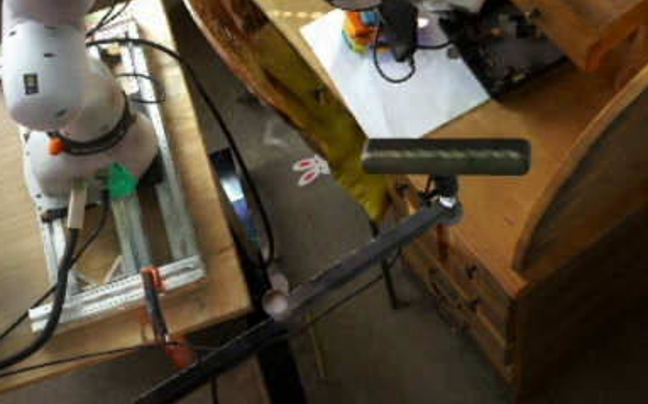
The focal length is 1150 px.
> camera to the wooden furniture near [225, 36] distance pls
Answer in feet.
Approximately 6.6 ft.
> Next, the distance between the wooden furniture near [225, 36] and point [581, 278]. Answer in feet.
Approximately 2.4 ft.
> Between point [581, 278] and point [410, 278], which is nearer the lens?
Point [581, 278].
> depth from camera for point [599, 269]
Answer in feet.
Approximately 6.3 ft.
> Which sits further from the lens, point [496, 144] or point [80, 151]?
Point [80, 151].
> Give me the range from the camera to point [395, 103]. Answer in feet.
Approximately 6.0 ft.
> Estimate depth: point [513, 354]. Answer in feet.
Approximately 6.8 ft.
